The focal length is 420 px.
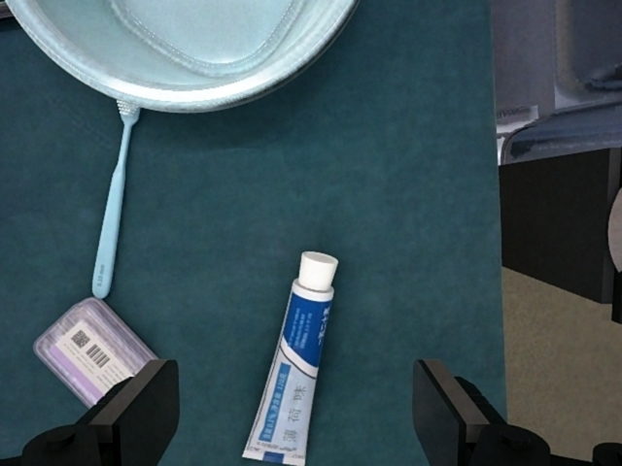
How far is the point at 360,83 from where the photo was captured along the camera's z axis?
0.362 m

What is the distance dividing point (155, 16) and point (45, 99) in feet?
0.399

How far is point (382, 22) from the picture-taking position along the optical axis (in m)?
0.357

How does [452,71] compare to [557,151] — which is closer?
[452,71]

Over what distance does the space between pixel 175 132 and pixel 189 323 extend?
0.172 meters

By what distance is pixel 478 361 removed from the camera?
0.383 m

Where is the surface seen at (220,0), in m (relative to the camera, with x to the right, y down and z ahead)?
(-0.076, -0.195, 0.351)

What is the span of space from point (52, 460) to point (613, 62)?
0.546 meters

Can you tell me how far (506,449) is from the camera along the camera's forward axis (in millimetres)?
77

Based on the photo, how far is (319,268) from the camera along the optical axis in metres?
0.335

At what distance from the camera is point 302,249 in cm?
37.5

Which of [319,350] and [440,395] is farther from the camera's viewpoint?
[319,350]

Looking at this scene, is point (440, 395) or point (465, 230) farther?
point (465, 230)

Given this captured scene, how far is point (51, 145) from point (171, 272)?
153 millimetres

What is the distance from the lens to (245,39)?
13.96 inches

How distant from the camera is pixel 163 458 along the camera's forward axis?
0.395 metres

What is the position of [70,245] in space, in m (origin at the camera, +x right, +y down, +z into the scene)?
(-0.217, 0.011, 0.377)
